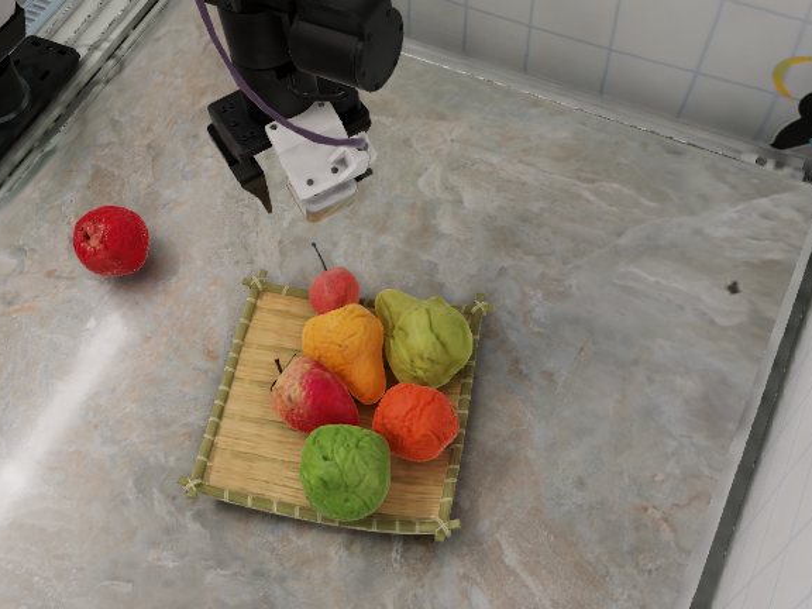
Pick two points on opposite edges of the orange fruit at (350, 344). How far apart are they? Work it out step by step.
Physical size ≈ 7.3 cm
Endpoints: (317, 315), (384, 373)
Size in the image = √((384 - 317)² + (373 - 315)²) = 89 px
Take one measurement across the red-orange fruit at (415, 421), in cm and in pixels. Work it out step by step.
Physical size ≈ 6.3 cm
Endpoints: (386, 392), (444, 449)
Size in the image = √((444 - 386)² + (449 - 392)²) = 81 px
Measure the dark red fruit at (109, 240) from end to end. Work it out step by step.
Physical size ≈ 6.8 cm
Endpoints: (74, 248), (149, 233)
Size in the image = √((149 - 74)² + (248 - 233)²) = 76 px
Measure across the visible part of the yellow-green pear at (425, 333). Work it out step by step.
Physical size ≈ 7.2 cm
Endpoints: (418, 300), (438, 386)
Size in the image = √((438 - 418)² + (386 - 300)²) = 88 px
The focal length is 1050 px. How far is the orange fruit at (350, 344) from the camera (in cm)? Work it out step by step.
Distance from the camera = focal length × physical size / size in the image = 1050 × 7.3 / 89 = 86.1 cm
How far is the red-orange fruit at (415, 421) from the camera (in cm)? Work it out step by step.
Distance from the camera = focal length × physical size / size in the image = 1050 × 6.3 / 81 = 81.7 cm
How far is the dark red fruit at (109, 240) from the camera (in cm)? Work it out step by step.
Distance from the camera = focal length × physical size / size in the image = 1050 × 6.8 / 76 = 93.9 cm
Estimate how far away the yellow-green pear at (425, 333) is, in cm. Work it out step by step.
Distance from the camera = focal length × physical size / size in the image = 1050 × 7.2 / 88 = 85.9 cm
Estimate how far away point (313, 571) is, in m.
0.81
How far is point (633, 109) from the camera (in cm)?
109.2
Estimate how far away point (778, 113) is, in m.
1.01
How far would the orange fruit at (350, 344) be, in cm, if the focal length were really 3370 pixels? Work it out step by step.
Distance from the camera = focal length × physical size / size in the image = 3370 × 7.3 / 89 = 276.4 cm
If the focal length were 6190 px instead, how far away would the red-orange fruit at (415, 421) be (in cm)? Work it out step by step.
Distance from the camera = focal length × physical size / size in the image = 6190 × 6.3 / 81 = 481.4 cm
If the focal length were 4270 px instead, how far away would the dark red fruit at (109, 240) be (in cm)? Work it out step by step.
Distance from the camera = focal length × physical size / size in the image = 4270 × 6.8 / 76 = 382.1 cm
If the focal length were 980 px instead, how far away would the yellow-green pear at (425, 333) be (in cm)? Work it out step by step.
Distance from the camera = focal length × physical size / size in the image = 980 × 7.2 / 88 = 80.2 cm
